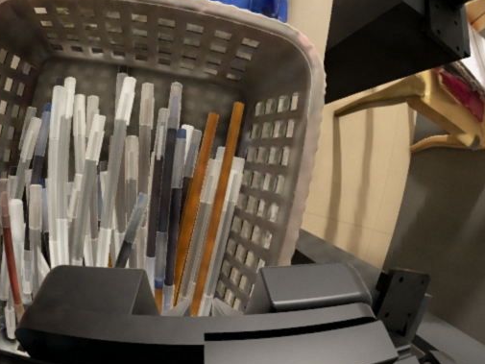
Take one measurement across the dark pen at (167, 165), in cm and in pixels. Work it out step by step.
Real size ≈ 14.1 cm
Opposite edges: (156, 288), (176, 82)
Size in the image = sqrt((176 - 156)^2 + (288 - 82)^2) = 207 px
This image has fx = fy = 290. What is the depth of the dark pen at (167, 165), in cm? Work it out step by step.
Depth = focal length * real size / size in the image = 290 * 14.1 / 207 = 19.8 cm
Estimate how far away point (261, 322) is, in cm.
3.8
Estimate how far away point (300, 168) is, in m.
0.145
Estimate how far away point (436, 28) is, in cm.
21.4
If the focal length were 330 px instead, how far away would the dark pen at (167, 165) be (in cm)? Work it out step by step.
Depth = focal length * real size / size in the image = 330 * 14.1 / 207 = 22.5 cm
